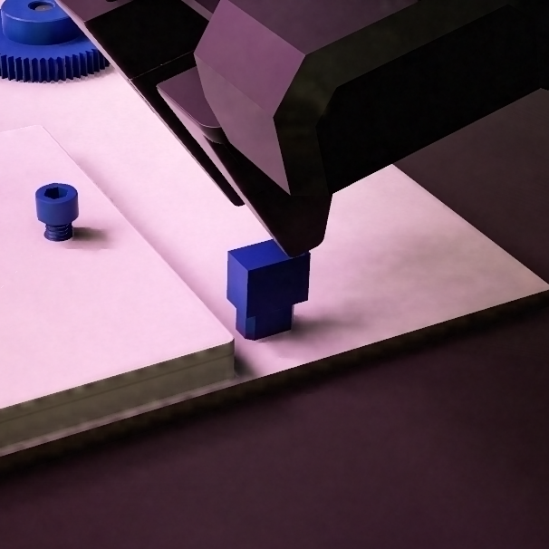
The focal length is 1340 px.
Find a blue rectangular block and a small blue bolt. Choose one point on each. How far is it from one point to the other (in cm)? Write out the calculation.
Blue rectangular block: pixel (272, 291), depth ≈ 38.5 cm
Small blue bolt: pixel (56, 206), depth ≈ 40.2 cm
Gap across the image ≈ 7.0 cm
Depth gap = 40.2 − 38.5 = 1.7 cm
Total distance = √(gap across the image² + depth gap²) = √(7.0² + 1.7²) = 7.2 cm
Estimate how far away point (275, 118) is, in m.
0.250
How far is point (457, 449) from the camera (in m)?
0.367
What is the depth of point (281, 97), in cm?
24.9
